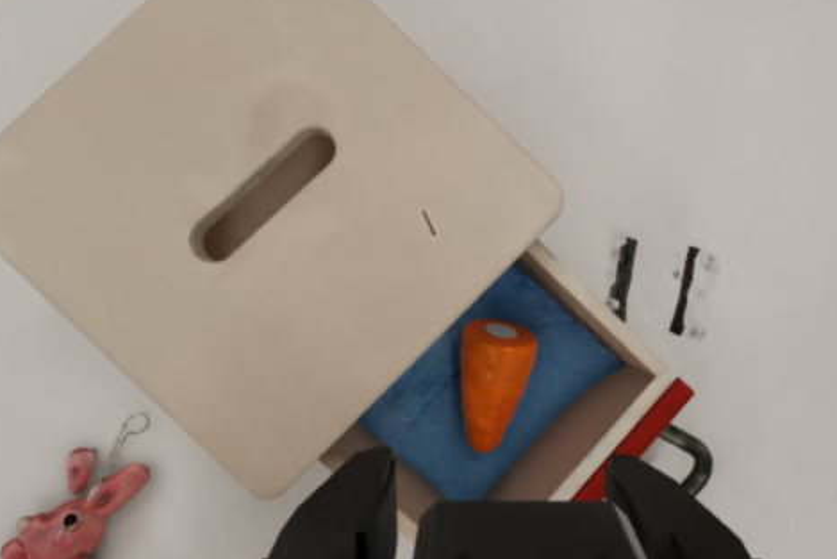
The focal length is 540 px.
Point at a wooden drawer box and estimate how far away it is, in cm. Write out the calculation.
Location: (223, 129)
Opposite edges: (209, 455), (513, 140)
Size in pixels = sqrt((513 - 209)^2 + (455 - 140)^2) = 438 px
True size ≈ 14.9 cm
Distance from the camera = focal length * true size / size in pixels = 540 * 14.9 / 438 = 18.4 cm
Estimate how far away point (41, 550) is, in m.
0.26
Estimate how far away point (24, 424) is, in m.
0.28
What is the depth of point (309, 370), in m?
0.18
